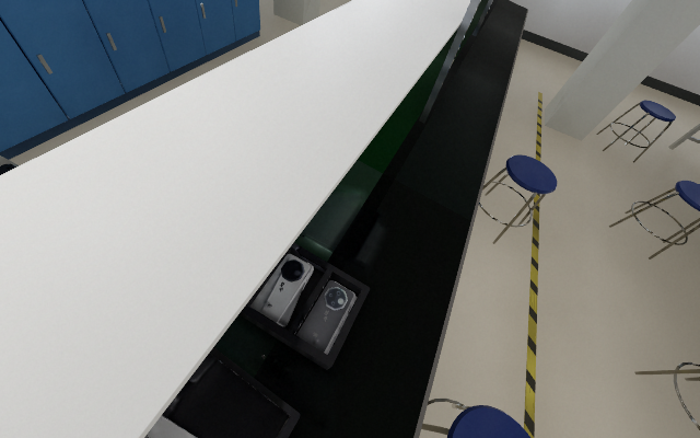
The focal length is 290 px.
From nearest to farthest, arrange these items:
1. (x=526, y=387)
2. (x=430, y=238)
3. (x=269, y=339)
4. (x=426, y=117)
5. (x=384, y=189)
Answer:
(x=269, y=339)
(x=430, y=238)
(x=384, y=189)
(x=426, y=117)
(x=526, y=387)

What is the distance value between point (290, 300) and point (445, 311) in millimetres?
441

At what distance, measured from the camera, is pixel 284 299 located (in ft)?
2.292

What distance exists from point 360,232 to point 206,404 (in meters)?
0.564

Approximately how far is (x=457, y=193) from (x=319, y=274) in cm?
65.7

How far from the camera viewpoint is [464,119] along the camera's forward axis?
1.452 metres

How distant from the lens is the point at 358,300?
0.731m

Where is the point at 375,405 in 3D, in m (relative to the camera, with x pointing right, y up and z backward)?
(0.058, -0.420, -0.649)

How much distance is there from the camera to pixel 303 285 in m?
0.728

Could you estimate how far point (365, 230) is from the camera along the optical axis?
917 mm

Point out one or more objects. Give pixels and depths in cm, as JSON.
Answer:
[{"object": "black tray", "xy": [329, 272], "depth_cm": 75.6}]

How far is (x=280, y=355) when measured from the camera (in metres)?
0.659

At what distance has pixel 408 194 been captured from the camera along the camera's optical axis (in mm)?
1055

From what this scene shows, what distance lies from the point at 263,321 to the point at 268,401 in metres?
0.158

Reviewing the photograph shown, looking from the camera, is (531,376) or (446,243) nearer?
(446,243)

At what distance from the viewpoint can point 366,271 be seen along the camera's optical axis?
0.836 meters

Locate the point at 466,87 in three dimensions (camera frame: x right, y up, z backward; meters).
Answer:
(0.674, 0.763, -1.667)

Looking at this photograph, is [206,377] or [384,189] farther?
[384,189]
